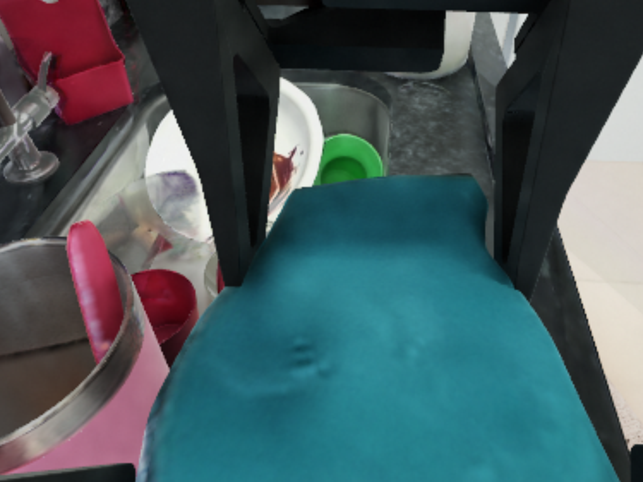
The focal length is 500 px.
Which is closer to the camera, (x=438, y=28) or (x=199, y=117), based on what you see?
(x=199, y=117)

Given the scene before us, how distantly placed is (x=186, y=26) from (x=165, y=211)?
53.1cm

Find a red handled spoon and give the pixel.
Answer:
(103, 321)

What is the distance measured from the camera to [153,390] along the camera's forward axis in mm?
210

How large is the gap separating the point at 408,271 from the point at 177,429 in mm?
62

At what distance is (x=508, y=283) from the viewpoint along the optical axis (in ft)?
0.38

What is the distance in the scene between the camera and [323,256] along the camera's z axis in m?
0.13

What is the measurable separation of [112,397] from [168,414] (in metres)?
0.10

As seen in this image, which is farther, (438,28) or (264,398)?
(438,28)

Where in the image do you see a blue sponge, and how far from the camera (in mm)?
(460, 386), 94 mm

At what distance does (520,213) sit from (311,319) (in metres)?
0.05

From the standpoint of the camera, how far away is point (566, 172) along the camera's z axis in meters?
0.10

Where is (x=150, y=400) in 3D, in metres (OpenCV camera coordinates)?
(-0.067, 0.063, 0.207)

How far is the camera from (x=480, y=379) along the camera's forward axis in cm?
9.5

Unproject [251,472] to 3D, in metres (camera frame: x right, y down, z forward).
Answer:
(-0.011, 0.037, 0.084)

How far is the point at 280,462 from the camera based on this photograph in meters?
0.09

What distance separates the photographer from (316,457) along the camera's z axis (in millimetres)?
85

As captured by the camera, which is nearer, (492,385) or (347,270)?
(492,385)

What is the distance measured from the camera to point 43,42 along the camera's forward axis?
21.39 inches
